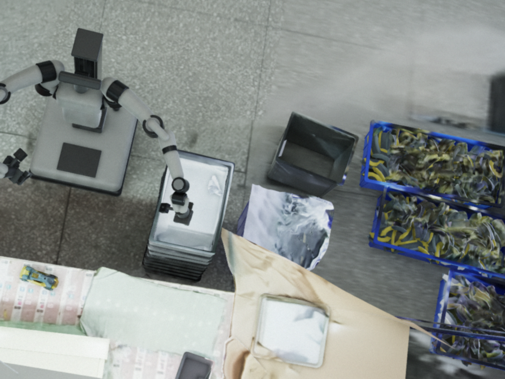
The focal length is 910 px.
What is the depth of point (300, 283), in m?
4.227
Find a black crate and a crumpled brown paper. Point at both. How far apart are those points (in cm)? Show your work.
Black crate: pixel (167, 252), depth: about 421.2 cm
Crumpled brown paper: pixel (240, 369), depth: about 408.1 cm
Offset in the image plane: about 61.9 cm
Depth offset = 421.2 - 408.1 = 13.1 cm
Distance = sqrt(offset in the image plane^2 + depth offset^2) = sqrt(61.9^2 + 13.1^2) = 63.3 cm
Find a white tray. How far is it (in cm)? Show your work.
Location: (279, 333)
Opposite edges: (254, 324), (326, 336)
Size in the image = sqrt((326 - 254)^2 + (336 - 324)^2) = 73 px
True size: about 33.9 cm
Distance = focal length * true size / size in the image = 910 * 33.9 / 73 = 422.6 cm
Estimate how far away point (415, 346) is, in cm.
508.0
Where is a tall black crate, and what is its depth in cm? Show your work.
Location: (340, 143)
Opposite edges: (279, 143), (348, 170)
Size in the image = sqrt((348 - 279)^2 + (170 - 143)^2) = 74 px
True size: about 39.4 cm
Distance = focal length * true size / size in the image = 910 * 39.4 / 74 = 484.5 cm
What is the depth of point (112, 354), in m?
4.011
